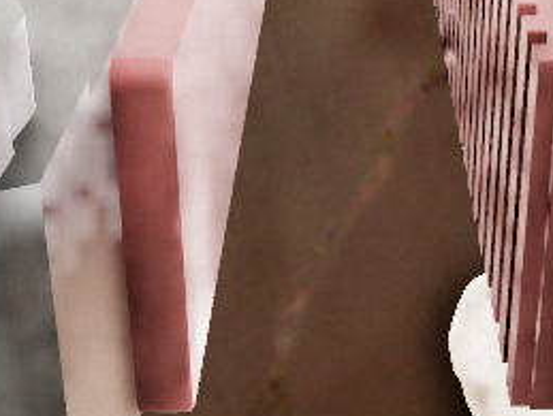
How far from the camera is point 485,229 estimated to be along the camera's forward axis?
0.082 meters

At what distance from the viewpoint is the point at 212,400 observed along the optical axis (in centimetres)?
15.3

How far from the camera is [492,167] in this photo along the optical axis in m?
0.078

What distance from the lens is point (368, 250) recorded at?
156 mm

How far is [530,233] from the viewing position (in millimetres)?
63

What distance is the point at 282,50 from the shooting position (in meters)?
0.163

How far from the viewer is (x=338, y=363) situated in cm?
15.3

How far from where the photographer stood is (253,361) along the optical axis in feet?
0.504

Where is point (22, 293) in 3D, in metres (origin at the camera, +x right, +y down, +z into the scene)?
(-0.010, 0.003, 0.048)

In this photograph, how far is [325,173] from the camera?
15.9 centimetres

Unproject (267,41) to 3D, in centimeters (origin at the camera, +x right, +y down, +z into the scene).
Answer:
(-0.1, -2.2, 16.4)

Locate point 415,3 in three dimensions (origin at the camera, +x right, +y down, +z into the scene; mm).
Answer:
(19, -28, 164)
